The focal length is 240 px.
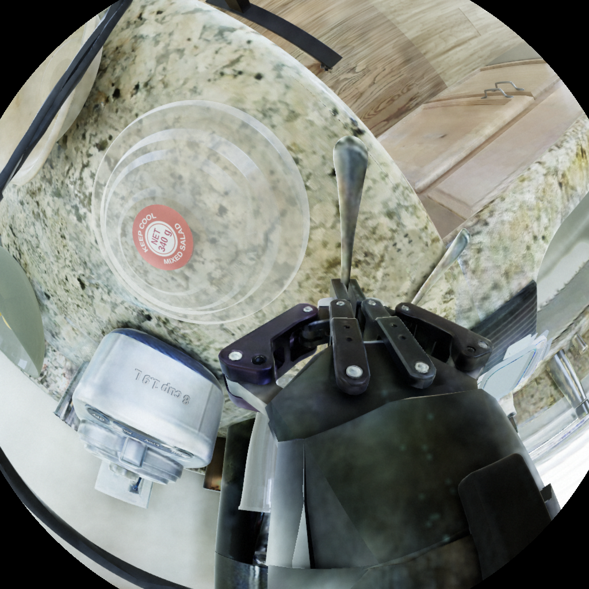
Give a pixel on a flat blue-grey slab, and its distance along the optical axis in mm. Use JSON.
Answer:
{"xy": [503, 375], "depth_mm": 296}

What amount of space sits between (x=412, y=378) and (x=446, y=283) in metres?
0.192

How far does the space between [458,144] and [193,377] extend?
0.591m

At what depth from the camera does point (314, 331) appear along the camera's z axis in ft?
0.397

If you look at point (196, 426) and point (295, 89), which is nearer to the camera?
point (295, 89)

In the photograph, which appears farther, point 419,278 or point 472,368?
point 419,278

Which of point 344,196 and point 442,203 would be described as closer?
point 344,196

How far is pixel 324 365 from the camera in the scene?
0.087 metres

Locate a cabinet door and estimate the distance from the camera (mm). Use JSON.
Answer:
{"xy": [427, 141], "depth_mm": 434}

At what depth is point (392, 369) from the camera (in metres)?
0.082

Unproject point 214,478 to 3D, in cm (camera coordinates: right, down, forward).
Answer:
(-18.1, 41.4, 39.8)

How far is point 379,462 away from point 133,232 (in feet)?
0.623

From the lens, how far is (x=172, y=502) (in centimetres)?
34.1

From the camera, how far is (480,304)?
0.760 ft

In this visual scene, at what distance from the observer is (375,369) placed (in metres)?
0.083

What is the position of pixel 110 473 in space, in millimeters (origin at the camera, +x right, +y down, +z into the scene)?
(-385, 376, 283)

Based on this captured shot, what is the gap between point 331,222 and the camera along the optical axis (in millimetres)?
183

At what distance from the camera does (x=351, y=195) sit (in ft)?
0.423

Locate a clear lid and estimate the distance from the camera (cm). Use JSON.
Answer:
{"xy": [161, 192], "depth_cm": 13.0}

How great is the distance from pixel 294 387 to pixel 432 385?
0.051m
